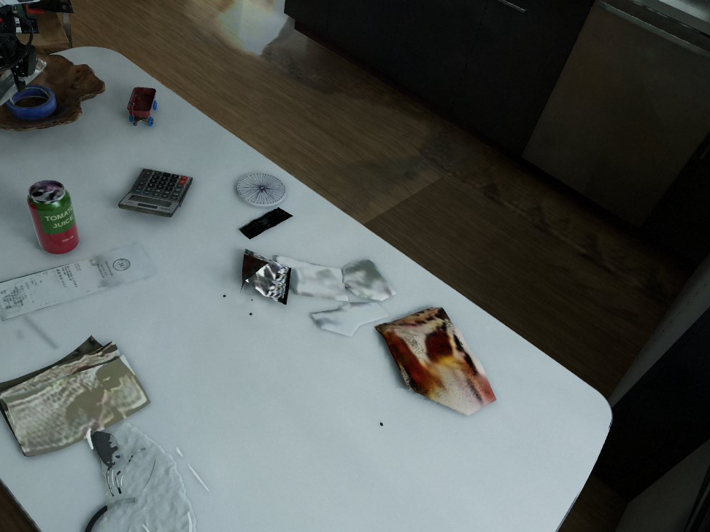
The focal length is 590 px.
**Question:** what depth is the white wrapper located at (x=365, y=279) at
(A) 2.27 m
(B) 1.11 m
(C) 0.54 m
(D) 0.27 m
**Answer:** B

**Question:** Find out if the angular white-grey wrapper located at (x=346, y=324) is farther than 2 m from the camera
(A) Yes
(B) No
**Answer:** B

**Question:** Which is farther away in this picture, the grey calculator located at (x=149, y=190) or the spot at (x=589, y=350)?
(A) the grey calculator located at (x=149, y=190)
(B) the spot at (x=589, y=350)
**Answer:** B

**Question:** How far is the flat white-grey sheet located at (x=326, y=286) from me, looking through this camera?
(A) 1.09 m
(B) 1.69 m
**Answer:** A

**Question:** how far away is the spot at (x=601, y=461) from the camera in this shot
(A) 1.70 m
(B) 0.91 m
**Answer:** A

